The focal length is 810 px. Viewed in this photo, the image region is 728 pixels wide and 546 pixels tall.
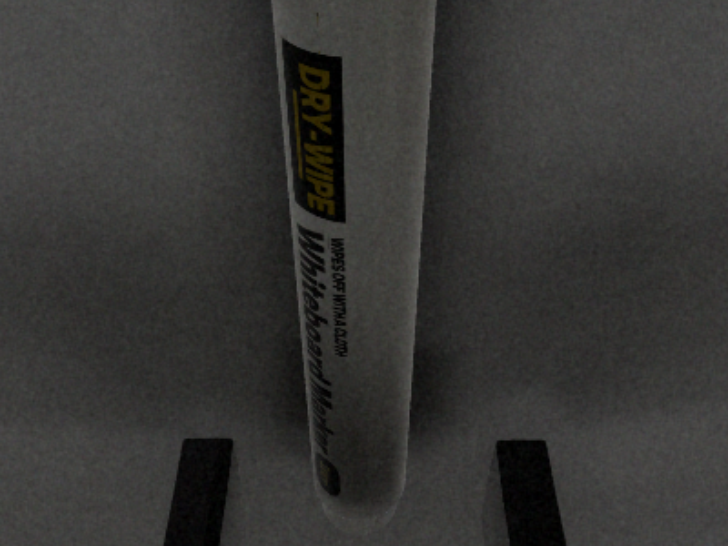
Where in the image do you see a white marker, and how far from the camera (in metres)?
[350, 119], 0.074 metres

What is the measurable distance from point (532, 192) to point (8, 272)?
7.0 centimetres

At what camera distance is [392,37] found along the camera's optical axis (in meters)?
0.069

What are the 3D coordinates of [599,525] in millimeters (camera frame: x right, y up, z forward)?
(45, -49, 160)

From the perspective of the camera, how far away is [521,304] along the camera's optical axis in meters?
0.116

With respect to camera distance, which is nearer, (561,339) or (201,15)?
(201,15)

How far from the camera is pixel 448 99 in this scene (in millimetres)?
91

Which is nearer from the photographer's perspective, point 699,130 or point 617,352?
point 699,130

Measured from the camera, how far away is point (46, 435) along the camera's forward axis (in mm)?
136

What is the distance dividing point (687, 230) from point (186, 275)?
66 millimetres

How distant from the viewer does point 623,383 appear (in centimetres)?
12.9

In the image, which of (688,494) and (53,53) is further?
(688,494)

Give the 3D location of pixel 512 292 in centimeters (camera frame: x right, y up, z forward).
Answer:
(2.1, -0.3, 11.4)

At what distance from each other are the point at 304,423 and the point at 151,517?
4.3 centimetres

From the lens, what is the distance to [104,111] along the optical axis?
0.299 feet

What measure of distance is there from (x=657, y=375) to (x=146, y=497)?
92 millimetres

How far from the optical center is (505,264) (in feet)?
0.360

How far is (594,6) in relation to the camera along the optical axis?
0.083 m
